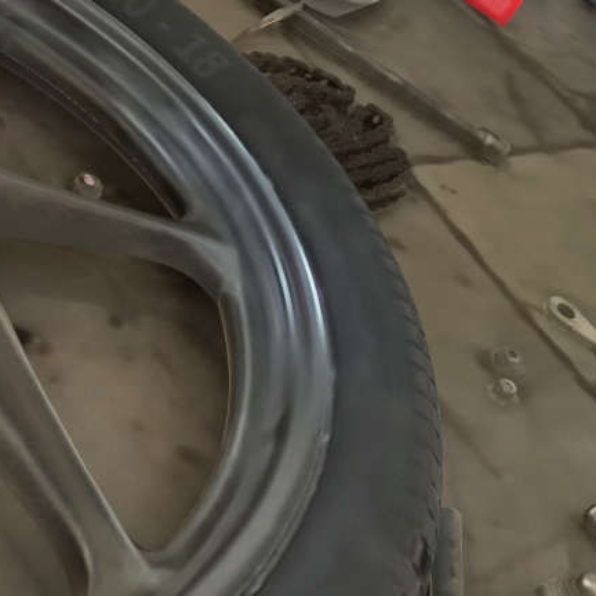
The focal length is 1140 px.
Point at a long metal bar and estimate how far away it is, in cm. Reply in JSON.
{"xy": [392, 80], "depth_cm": 87.0}
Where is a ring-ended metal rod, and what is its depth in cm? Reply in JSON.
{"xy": [577, 322], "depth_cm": 77.7}
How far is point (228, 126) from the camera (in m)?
0.608
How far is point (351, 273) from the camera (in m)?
0.555
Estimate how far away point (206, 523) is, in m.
0.443
